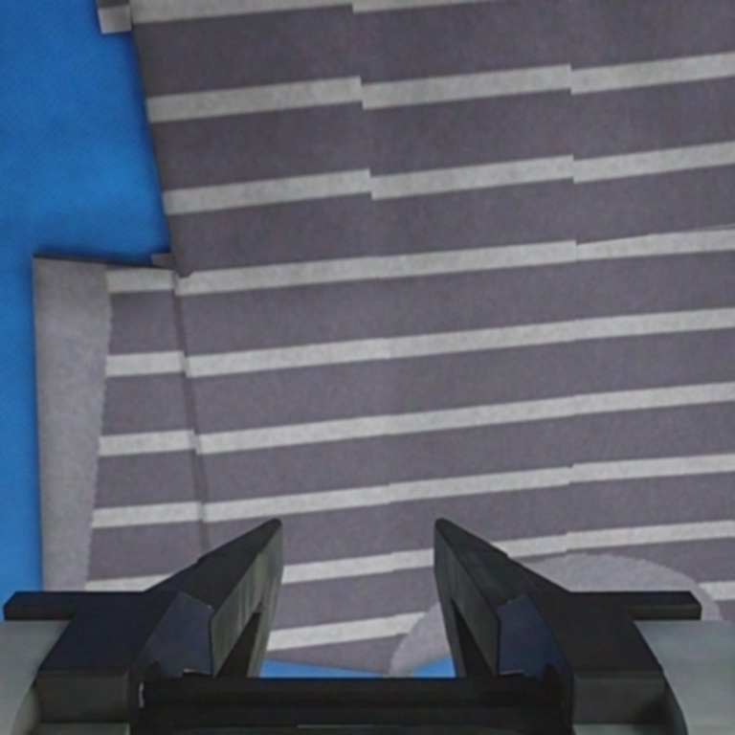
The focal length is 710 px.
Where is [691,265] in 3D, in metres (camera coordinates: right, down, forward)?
(0.106, -0.033, 0.231)

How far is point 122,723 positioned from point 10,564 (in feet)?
0.588

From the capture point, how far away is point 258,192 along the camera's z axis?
8.31 inches

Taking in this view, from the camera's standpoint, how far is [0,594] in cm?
24.0

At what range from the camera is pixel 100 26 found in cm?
20.0

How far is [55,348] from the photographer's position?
216 millimetres

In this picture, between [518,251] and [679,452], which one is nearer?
[518,251]

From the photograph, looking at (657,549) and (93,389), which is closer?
(93,389)

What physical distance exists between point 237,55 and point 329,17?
0.028 metres

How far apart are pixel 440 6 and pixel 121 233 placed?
0.115m

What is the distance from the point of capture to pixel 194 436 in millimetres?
228

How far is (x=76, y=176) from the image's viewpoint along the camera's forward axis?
0.686 ft

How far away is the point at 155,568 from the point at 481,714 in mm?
172

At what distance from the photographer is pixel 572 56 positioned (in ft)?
0.692

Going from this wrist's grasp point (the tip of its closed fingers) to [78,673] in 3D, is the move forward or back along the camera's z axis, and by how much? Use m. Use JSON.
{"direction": "back", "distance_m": 0.092}

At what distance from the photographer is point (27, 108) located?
8.00 inches

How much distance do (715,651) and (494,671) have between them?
0.129 ft

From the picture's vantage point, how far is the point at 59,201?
211 millimetres

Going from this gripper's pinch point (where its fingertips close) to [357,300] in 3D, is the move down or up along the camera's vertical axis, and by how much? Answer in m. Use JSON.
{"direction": "up", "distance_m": 0.065}

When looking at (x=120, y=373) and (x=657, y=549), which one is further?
(x=657, y=549)

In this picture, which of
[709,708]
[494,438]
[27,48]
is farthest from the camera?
[494,438]

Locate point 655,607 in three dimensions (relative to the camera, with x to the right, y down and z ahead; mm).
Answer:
(39, 33, 97)

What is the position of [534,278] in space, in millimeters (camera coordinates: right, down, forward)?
(54, -29, 227)

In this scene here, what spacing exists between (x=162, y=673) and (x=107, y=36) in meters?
0.178

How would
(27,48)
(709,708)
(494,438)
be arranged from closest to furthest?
(709,708)
(27,48)
(494,438)

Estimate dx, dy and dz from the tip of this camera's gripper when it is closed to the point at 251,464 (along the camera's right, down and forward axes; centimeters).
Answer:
(-3.6, -1.2, 5.6)

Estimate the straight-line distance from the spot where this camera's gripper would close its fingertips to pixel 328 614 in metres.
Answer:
0.086
